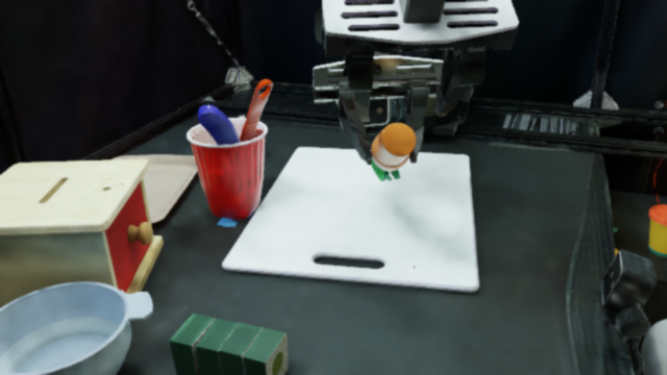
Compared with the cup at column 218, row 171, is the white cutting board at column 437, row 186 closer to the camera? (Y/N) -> N.
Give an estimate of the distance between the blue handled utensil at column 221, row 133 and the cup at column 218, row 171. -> Around 5.5 cm, point to point.
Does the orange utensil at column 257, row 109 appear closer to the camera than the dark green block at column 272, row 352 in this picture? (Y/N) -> N.
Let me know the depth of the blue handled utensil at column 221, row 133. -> Estimated at 65.5 cm.
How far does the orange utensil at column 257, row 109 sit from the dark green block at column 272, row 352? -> About 31.1 cm, straight-line.
